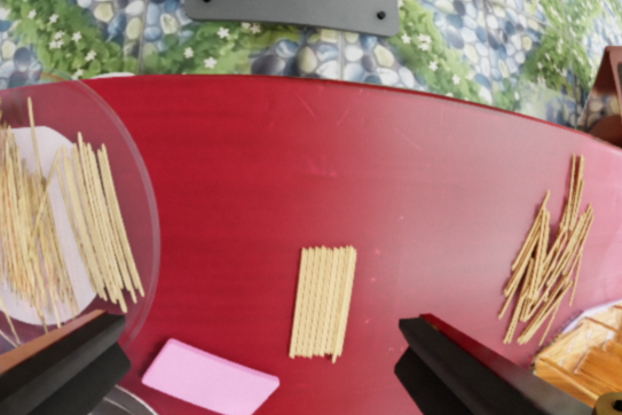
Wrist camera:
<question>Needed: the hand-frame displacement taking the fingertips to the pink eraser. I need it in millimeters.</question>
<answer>Left by 20 millimeters, down by 42 millimeters, forward by 30 millimeters.</answer>
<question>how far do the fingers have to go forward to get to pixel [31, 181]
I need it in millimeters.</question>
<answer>Approximately 8 millimeters.</answer>
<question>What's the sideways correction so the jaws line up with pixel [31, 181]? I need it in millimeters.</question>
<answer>Left by 109 millimeters.</answer>
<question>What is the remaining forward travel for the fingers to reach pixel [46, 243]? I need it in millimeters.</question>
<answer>Approximately 11 millimeters.</answer>
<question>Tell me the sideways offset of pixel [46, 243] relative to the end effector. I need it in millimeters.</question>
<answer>Left by 102 millimeters.</answer>
